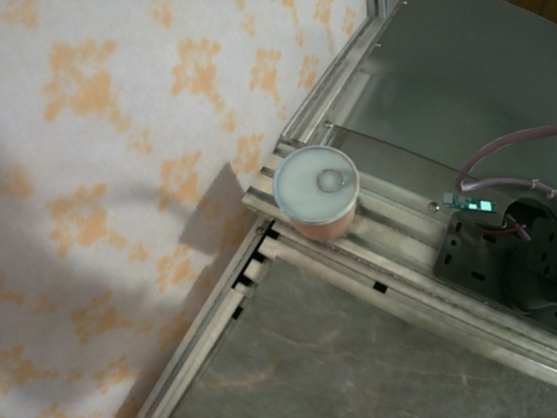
Compute the depth of the cylindrical container located at (321,170) in camera coordinates. Use meters. Answer in a sentence.
Along the camera's viewing axis, the cylindrical container located at (321,170) is 0.243 metres out.
Depth estimate for the surface at (496,120), please. Use meters. Answer in a sentence.
Measured from the camera, the surface at (496,120) is 0.285 metres away.
Can you tell if the surface at (433,138) is closer to the camera than the surface at (335,88)?
yes
Can you tell how far the surface at (500,351) is from the camera in meters? Answer in a sentence.
The surface at (500,351) appears at a camera distance of 0.205 metres.
I want to know how far the surface at (184,41) is from the camera. Use meters. Answer in a sentence.
The scene depth at the surface at (184,41) is 0.179 metres.
